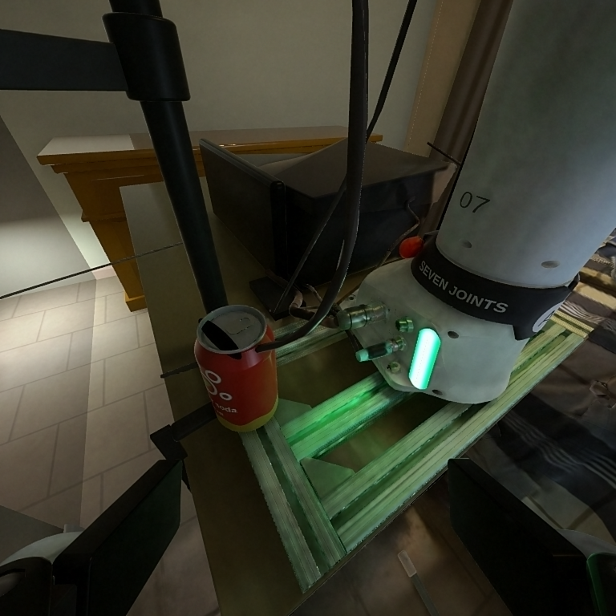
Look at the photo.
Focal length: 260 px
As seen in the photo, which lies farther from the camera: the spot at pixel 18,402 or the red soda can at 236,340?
the spot at pixel 18,402
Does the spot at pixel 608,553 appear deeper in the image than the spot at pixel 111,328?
no
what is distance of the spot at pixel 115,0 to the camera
16.7 cm
